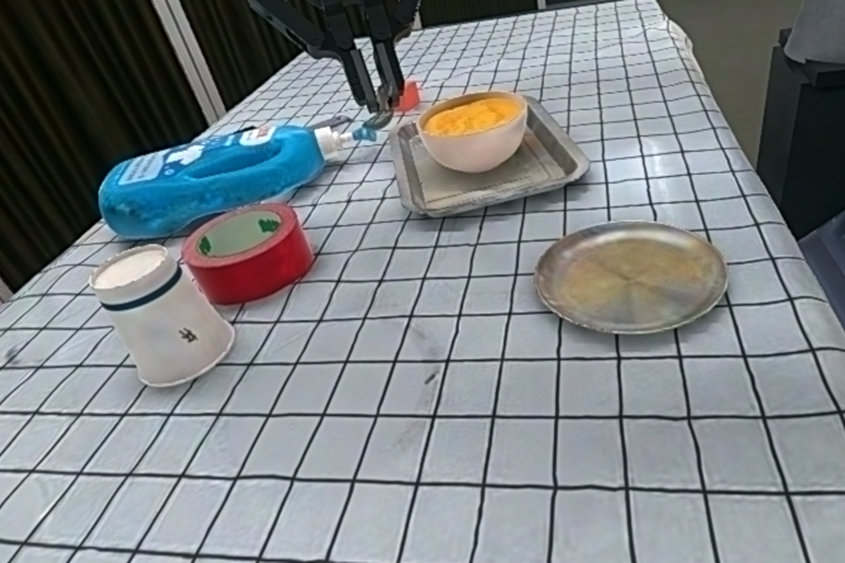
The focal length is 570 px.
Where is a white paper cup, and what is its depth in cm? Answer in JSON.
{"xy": [160, 348], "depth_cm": 39.8}
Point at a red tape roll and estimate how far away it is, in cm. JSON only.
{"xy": [244, 235], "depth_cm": 53.1}
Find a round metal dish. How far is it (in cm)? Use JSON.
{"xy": [653, 268], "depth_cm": 42.5}
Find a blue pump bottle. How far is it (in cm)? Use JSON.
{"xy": [196, 175], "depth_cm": 59.2}
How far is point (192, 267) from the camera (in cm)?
46.2
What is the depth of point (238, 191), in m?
0.58
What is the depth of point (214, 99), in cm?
114.5
